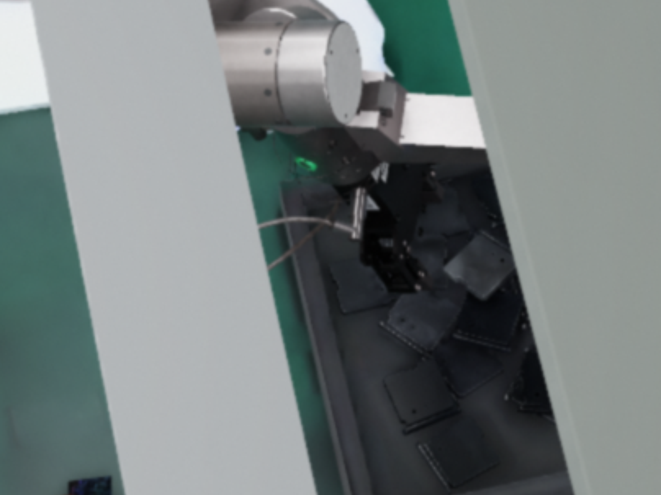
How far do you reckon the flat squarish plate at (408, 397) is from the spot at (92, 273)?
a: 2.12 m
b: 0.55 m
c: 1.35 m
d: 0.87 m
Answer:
d
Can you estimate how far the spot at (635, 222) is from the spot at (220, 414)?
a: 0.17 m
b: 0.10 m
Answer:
a
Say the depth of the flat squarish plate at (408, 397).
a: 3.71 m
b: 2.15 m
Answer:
b
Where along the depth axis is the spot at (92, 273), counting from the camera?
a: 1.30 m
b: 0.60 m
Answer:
a
